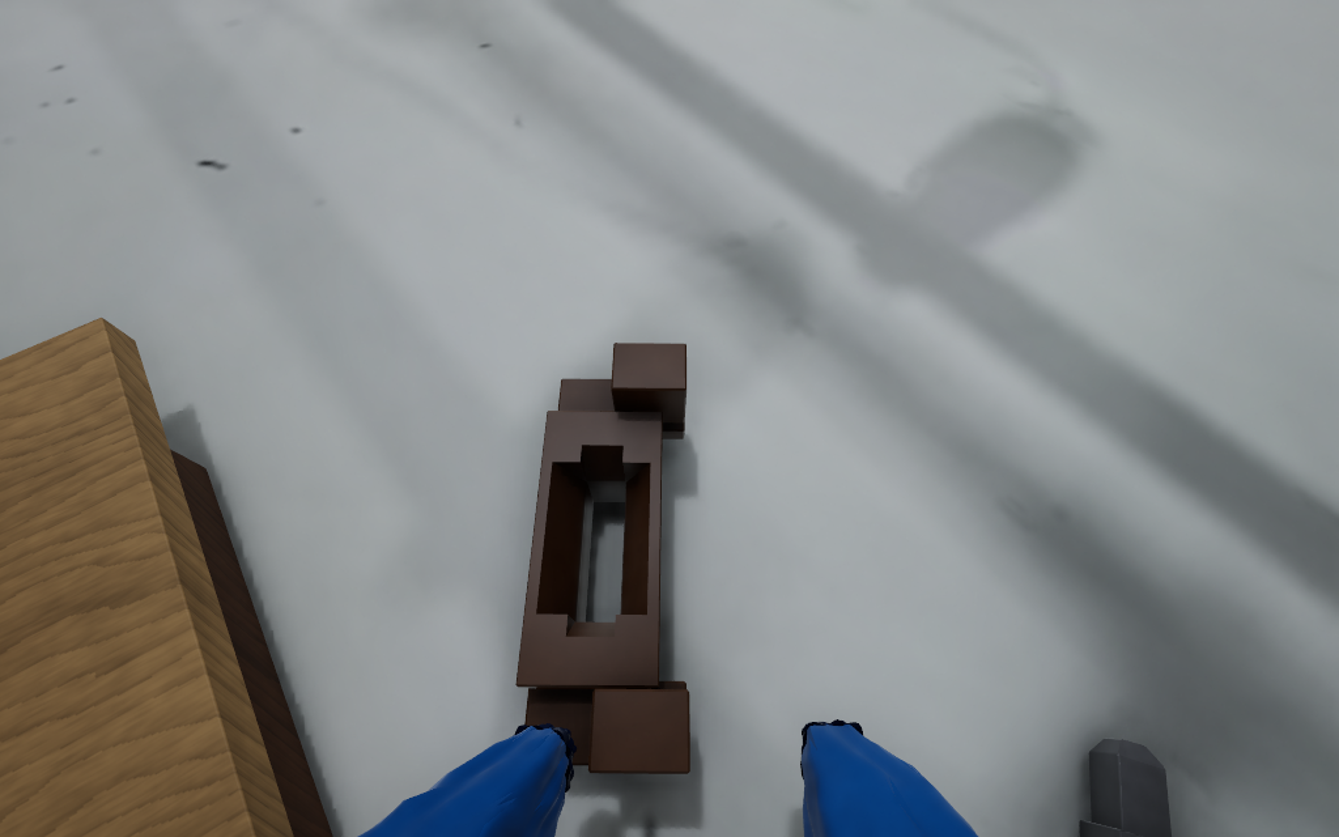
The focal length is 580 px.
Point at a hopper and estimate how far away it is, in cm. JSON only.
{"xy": [581, 676], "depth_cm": 10.5}
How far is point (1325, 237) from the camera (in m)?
0.190
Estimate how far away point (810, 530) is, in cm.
14.4
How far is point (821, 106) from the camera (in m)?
0.218
